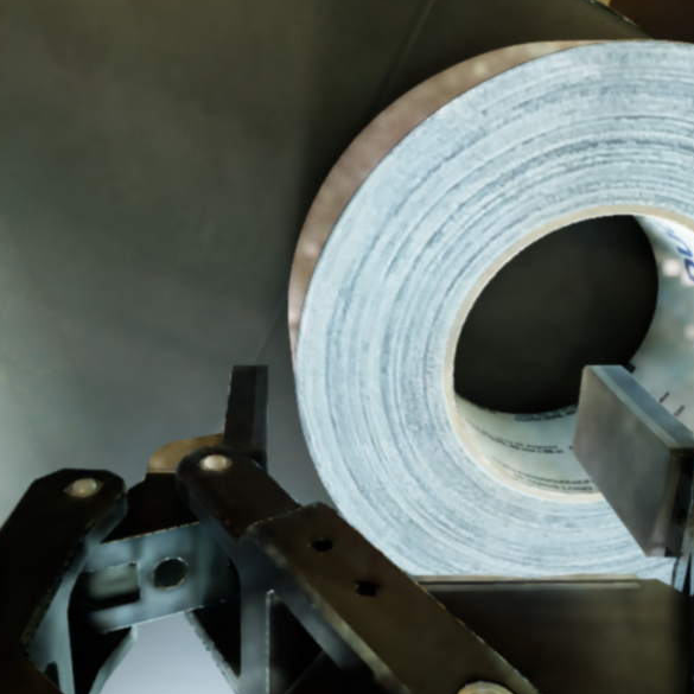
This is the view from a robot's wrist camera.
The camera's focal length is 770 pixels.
* **depth reading for the point at (577, 91):** 17.2 centimeters.
* **the point at (648, 61) vs the point at (332, 452) farther:** The point at (332, 452).
* **depth reading for the point at (606, 179):** 18.0 centimeters.
* **the point at (48, 152) ↔ the point at (577, 91) distance:** 14.0 centimeters.
* **depth to the point at (86, 104):** 20.6 centimeters.
